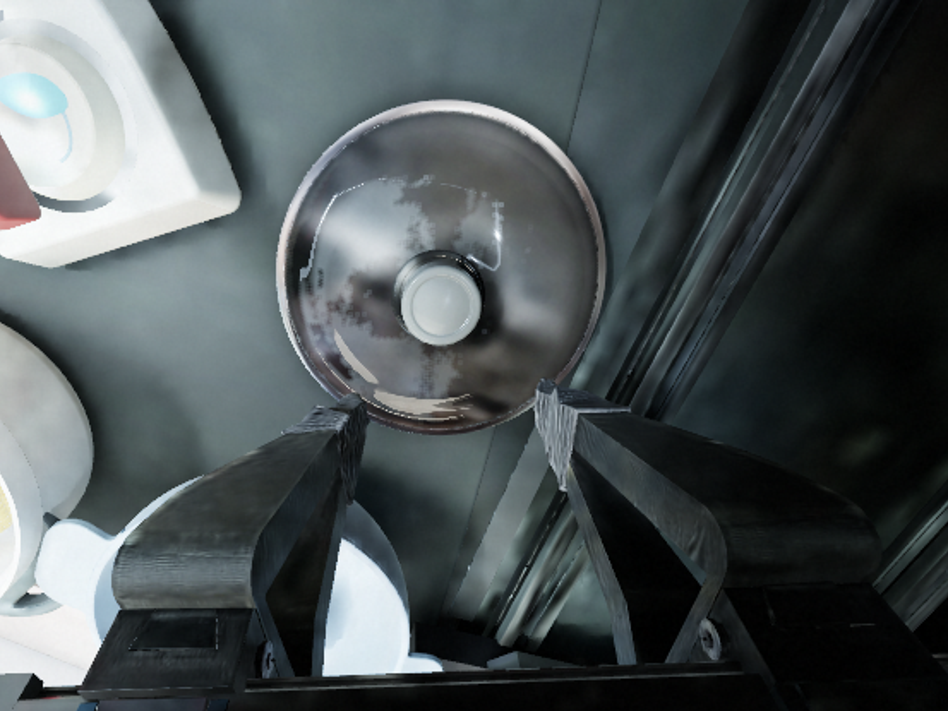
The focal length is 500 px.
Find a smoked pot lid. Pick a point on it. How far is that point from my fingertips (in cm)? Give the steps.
Where the fingertips would meet: at (449, 395), depth ≈ 14.0 cm
Smoked pot lid: at (448, 276), depth ≈ 16.0 cm
Forward = object depth - fingertip depth = 16.0 - 14.0 = 2.0 cm
Right of the fingertips ≈ 0.1 cm
Down from the fingertips ≈ -3.8 cm
Straight-line distance = √(forward² + right² + down²) = √(2.0² + 0.1² + (-3.8)²) = 4.3 cm
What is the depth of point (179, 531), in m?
0.07
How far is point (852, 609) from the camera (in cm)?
6.3
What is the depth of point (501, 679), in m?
0.06
